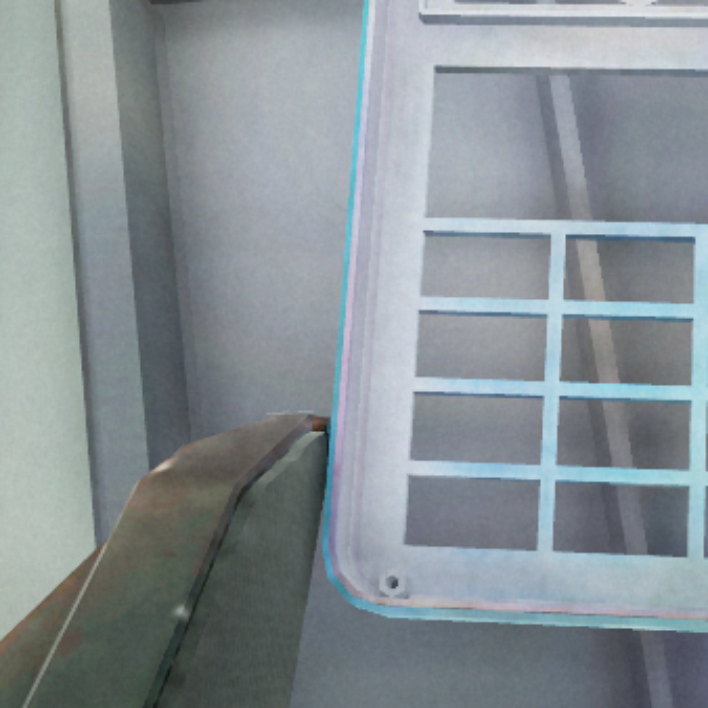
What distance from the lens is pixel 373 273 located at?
0.116 m

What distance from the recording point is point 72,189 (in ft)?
0.583

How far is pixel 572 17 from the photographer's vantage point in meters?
0.119

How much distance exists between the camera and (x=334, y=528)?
10.2cm

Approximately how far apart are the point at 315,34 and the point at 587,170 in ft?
0.155

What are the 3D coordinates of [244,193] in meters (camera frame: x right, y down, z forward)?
(-0.016, -0.023, 0.175)

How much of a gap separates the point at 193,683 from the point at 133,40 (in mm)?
125

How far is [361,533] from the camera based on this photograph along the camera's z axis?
108mm

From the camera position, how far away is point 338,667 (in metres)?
0.152

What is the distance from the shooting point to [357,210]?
111mm

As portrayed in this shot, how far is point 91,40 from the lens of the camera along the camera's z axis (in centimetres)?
16.5

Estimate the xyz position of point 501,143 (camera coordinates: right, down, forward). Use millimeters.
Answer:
(23, -31, 173)

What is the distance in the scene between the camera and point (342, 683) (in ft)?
0.496

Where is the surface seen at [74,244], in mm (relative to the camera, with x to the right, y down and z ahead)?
(-41, -15, 175)
